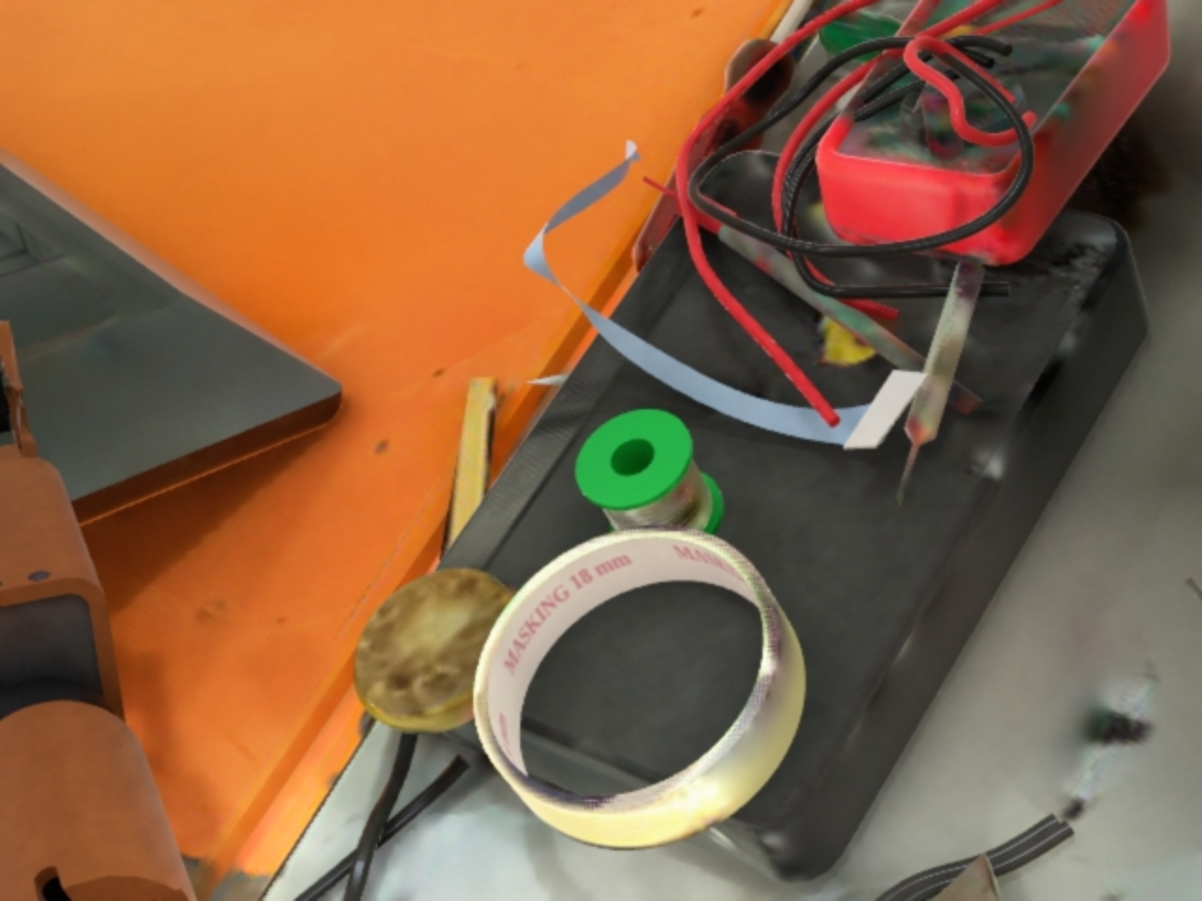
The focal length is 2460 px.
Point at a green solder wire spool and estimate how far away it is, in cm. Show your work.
Location: (616, 473)
Endpoints: (575, 470), (700, 472)
Size in pixels = sqrt((700 - 575)**2 + (472 - 470)**2) = 125 px
Actual size ~ 3.5 cm
Distance from the camera = focal length * actual size / size in pixels = 2460 * 3.5 / 125 = 68.9 cm
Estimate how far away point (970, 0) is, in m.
0.783
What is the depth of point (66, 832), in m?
0.515
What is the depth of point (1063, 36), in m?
0.752
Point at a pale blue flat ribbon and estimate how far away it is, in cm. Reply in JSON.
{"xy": [889, 400], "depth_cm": 67.3}
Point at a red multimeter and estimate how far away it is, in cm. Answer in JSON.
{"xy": [986, 173], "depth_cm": 69.7}
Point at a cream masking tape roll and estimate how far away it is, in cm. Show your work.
Location: (635, 554)
Endpoints: (516, 792), (766, 584)
Size in pixels = sqrt((766 - 516)**2 + (792 - 584)**2) = 325 px
Actual size ~ 8.5 cm
Distance from the camera = focal length * actual size / size in pixels = 2460 * 8.5 / 325 = 64.3 cm
